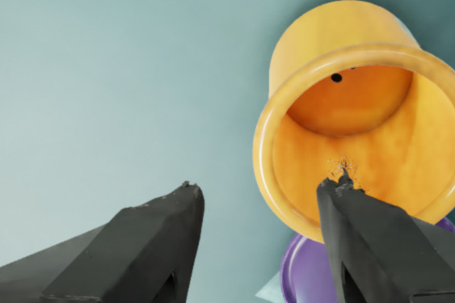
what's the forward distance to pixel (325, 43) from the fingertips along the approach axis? 4.1 centimeters
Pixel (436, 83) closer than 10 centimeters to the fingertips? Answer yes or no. yes
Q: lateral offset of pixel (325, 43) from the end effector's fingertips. right by 1.8 centimeters
